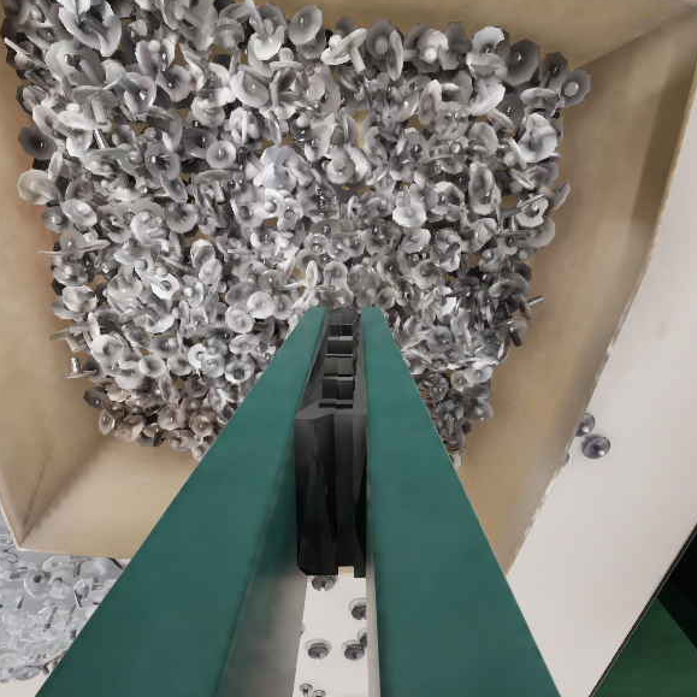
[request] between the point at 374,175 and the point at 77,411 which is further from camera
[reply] The point at 77,411.
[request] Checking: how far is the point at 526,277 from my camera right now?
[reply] Roughly 11.5 centimetres.
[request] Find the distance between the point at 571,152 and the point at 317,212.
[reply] Roughly 7.8 centimetres.
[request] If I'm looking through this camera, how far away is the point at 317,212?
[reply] Roughly 10.1 centimetres.
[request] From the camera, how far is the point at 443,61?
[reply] Roughly 9.0 centimetres.
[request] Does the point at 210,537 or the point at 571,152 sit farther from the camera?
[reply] The point at 571,152.
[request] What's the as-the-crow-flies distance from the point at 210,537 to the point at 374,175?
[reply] Roughly 9.8 centimetres.
